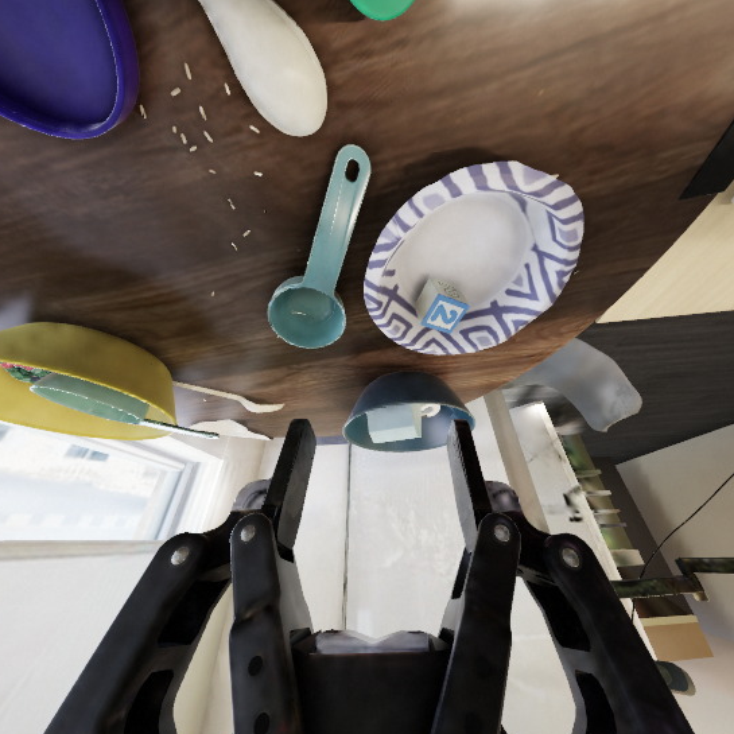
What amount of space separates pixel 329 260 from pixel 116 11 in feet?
0.39

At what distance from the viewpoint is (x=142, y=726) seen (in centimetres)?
6.7

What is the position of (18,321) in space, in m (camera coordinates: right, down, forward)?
(-0.320, -0.039, 0.277)

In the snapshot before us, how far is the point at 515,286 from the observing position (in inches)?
7.96

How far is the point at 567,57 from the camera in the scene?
115mm

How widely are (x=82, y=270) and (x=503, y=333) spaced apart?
1.136ft

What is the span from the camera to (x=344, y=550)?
1.33 meters

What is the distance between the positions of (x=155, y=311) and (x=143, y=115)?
0.16 metres

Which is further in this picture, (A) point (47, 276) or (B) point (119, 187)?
(A) point (47, 276)

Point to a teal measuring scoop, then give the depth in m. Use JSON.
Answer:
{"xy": [322, 314], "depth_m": 0.244}

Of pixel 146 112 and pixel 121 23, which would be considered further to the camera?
pixel 146 112

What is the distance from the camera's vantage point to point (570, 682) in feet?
0.20

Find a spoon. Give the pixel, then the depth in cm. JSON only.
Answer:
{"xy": [299, 109], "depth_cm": 13.2}

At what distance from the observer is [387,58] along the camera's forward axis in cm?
12.3

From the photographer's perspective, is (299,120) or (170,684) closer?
(170,684)

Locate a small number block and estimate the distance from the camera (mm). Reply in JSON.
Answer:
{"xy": [446, 314], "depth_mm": 198}

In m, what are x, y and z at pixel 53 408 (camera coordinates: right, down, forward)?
(-0.351, 0.052, 0.329)

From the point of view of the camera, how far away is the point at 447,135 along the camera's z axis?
0.463 feet

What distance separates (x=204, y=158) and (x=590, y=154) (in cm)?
22.7

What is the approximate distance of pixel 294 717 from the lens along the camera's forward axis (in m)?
0.05
